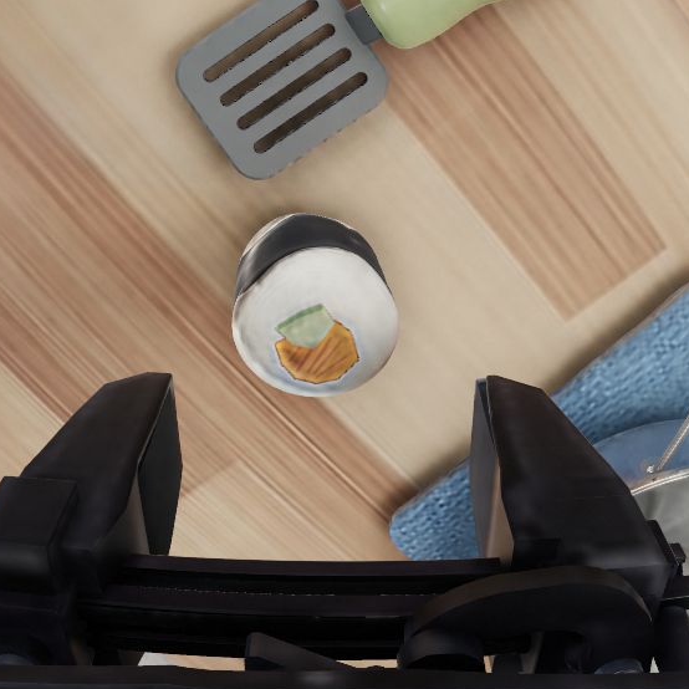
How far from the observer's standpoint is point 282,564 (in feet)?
0.340

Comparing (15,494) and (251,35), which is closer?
(15,494)

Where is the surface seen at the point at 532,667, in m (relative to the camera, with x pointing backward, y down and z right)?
(-0.097, 0.042, 0.024)

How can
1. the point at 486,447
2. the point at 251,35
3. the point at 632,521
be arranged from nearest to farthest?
the point at 632,521 → the point at 486,447 → the point at 251,35

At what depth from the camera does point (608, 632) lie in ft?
0.285

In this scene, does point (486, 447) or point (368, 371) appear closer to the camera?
point (486, 447)

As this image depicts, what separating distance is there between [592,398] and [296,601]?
0.383 ft

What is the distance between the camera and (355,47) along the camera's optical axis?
0.515ft

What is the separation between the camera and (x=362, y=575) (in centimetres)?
10.2

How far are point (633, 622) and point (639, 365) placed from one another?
0.367 feet

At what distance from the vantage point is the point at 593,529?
0.317ft

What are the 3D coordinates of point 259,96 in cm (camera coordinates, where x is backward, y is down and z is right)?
(-15.9, -5.0, -1.7)

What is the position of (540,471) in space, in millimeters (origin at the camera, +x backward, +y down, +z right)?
(-108, 18, 26)

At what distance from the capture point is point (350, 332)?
149 millimetres

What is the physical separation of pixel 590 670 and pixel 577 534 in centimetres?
1.7

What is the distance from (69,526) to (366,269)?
0.076m

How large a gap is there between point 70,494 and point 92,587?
0.040ft

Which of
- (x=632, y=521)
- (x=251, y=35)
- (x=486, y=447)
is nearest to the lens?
(x=632, y=521)

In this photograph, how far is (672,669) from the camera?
0.088 m

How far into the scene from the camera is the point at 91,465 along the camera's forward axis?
109 mm

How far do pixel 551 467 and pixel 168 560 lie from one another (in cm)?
5.3

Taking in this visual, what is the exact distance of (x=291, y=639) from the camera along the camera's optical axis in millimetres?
99
